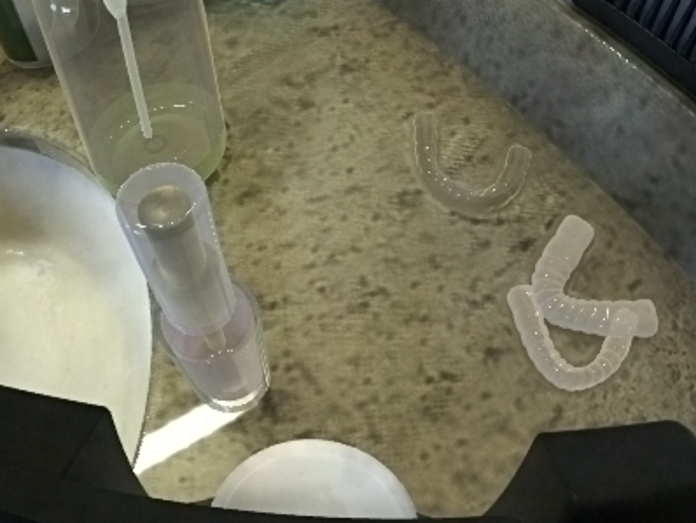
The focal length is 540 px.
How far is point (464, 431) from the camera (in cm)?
19.9
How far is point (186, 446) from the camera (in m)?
0.20
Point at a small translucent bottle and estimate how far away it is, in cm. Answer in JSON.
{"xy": [233, 350], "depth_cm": 15.1}
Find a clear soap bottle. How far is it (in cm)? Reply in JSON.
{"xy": [125, 51], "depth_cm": 19.1}
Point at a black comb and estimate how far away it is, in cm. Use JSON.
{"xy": [633, 27], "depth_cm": 22.4}
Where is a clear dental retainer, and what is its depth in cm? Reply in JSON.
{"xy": [642, 326], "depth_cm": 20.9}
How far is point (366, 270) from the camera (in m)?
0.25
